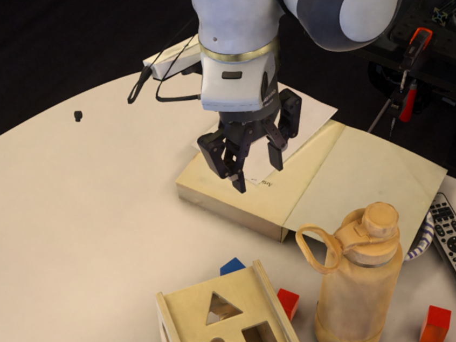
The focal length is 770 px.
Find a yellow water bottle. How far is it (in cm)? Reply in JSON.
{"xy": [356, 305], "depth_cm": 93.3}
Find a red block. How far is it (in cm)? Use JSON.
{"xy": [433, 326], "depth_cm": 100.6}
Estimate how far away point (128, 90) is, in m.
1.391
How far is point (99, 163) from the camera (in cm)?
127.2
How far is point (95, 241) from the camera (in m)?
1.166
